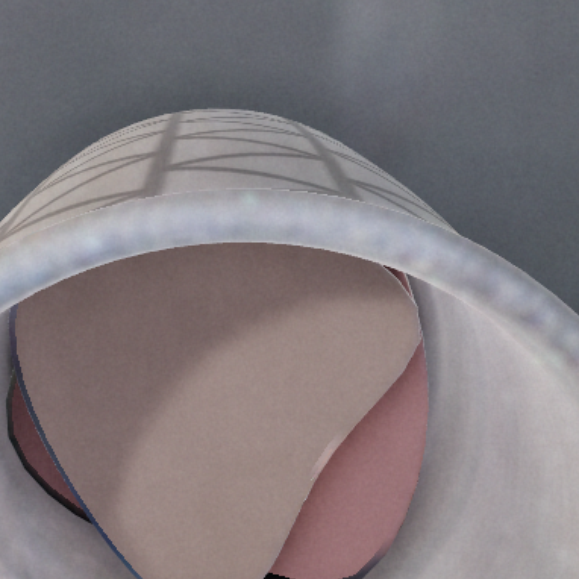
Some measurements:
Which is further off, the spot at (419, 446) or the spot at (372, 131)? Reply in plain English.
The spot at (372, 131), I'd say.

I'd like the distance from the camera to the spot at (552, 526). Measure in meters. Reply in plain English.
About 0.104m from the camera.

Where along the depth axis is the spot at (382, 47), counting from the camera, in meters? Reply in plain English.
The camera is 0.184m from the spot at (382, 47).

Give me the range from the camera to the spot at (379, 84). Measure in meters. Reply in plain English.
Its depth is about 0.185m.

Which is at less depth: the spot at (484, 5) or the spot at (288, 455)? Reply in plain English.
The spot at (288, 455), I think.

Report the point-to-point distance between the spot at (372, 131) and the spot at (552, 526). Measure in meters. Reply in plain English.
approx 0.101m

